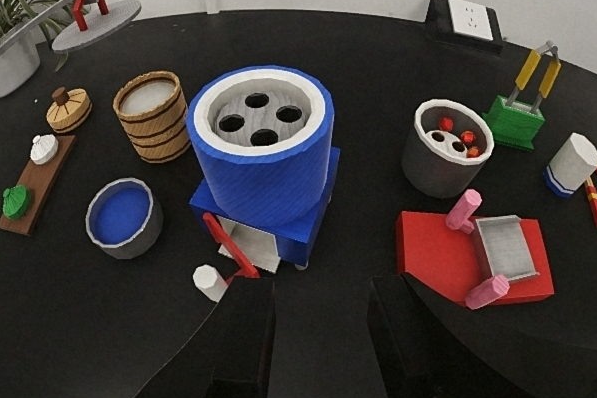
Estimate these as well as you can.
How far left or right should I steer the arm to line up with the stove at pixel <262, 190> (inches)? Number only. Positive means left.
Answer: +1.1
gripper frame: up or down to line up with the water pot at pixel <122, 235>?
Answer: down
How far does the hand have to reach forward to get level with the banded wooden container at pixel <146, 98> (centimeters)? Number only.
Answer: 20.3
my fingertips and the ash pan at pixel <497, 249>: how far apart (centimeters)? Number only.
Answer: 20.9
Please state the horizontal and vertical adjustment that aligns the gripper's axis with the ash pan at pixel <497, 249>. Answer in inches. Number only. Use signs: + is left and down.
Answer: -6.5, +1.9
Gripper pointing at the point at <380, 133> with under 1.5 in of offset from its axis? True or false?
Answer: false
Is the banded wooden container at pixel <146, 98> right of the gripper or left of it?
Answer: left
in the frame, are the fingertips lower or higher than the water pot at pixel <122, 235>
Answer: lower
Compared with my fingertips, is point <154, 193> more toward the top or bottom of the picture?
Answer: top
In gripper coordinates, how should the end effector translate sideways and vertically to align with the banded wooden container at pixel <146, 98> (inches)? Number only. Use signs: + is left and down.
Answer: +6.6, -3.3
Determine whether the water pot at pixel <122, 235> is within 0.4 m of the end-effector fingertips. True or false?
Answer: true
